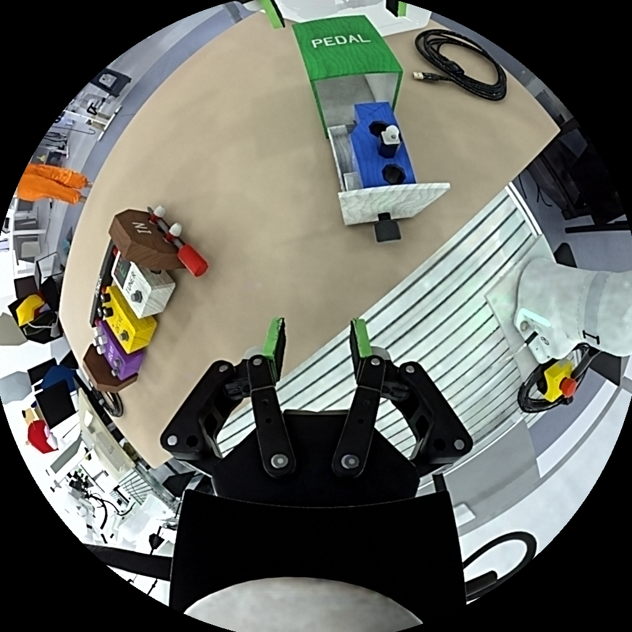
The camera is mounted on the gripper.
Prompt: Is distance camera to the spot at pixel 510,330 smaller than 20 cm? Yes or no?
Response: no

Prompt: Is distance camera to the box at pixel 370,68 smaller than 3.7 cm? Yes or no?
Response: no

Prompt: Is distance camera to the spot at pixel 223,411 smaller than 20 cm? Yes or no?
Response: yes

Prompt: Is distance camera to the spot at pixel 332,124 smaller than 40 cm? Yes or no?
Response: yes

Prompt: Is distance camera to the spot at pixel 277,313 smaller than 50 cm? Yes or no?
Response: yes

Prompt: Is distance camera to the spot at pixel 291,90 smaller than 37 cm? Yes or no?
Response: yes

